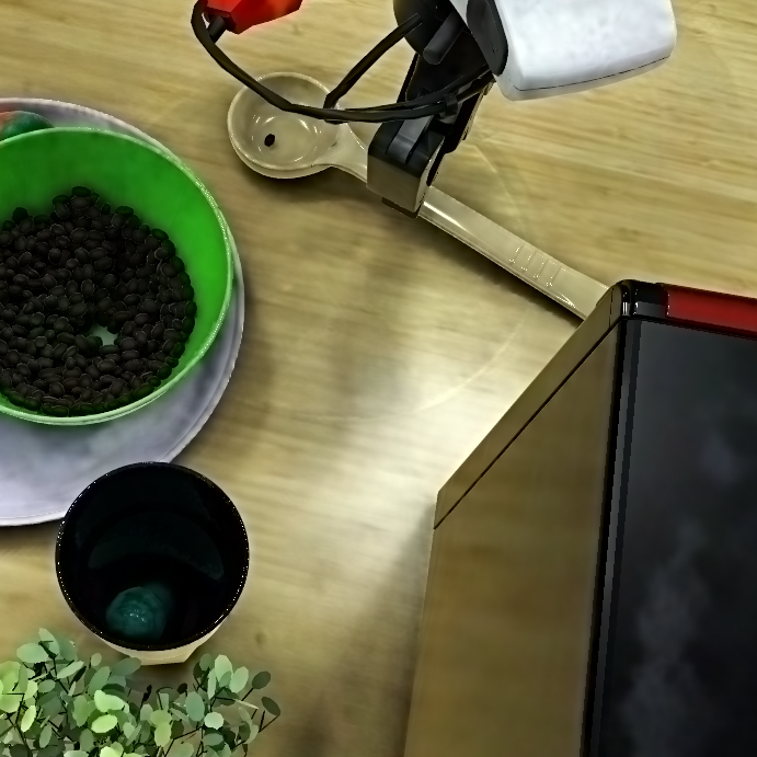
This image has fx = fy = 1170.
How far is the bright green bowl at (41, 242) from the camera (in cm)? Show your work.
Physical span ≈ 15.3 cm
Opposite edges: (20, 418), (115, 132)
Span in pixels = √((115 − 20)² + (418 − 132)²) = 301 px
Distance = focal length × physical span ÷ span in pixels = 1170 × 15.3 ÷ 301 = 59.5 cm
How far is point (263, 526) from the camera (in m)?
0.60
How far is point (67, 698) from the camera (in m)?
0.40
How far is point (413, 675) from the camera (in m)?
0.58
